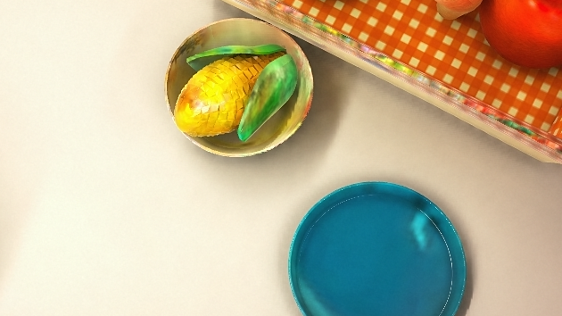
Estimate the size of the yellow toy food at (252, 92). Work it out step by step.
Real size ~ 6.2 cm
Edges: (185, 85), (290, 96)
Size in the image = sqrt((290 - 185)**2 + (96 - 85)**2) = 106 px
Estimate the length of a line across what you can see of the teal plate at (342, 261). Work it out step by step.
Real size ~ 9.9 cm
Edges: (288, 259), (465, 259)
Size in the image = 465 - 288 = 177 px
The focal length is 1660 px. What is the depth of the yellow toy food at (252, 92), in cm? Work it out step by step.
Distance from the camera = focal length * real size / size in the image = 1660 * 6.2 / 106 = 97.1 cm
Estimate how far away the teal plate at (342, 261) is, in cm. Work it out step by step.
Distance from the camera = focal length * real size / size in the image = 1660 * 9.9 / 177 = 92.8 cm
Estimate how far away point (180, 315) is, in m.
0.923
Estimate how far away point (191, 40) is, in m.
0.936
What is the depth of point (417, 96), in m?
0.964
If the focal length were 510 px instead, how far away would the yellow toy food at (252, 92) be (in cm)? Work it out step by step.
Distance from the camera = focal length * real size / size in the image = 510 * 6.2 / 106 = 29.8 cm
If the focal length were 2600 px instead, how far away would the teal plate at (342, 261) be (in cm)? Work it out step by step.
Distance from the camera = focal length * real size / size in the image = 2600 * 9.9 / 177 = 145.4 cm
